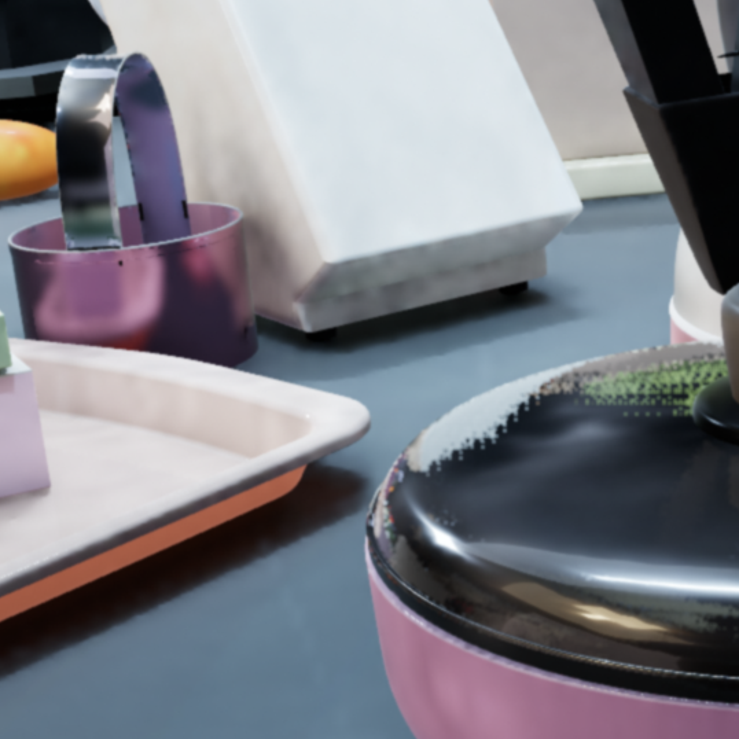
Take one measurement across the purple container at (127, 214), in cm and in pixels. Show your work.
Physical span: about 4.8 cm
Edge pixels: (23, 227), (222, 203)
Apparent span = sqrt((222 - 23)^2 + (227 - 203)^2) = 200 px
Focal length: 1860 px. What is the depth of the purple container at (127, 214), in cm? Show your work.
Distance from the camera = focal length * physical span / apparent span = 1860 * 4.8 / 200 = 44.6 cm
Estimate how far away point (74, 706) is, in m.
0.270
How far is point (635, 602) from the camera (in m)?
0.183
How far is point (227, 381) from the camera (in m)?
0.378
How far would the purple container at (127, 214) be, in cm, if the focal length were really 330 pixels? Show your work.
Distance from the camera = focal length * physical span / apparent span = 330 * 4.8 / 200 = 7.9 cm
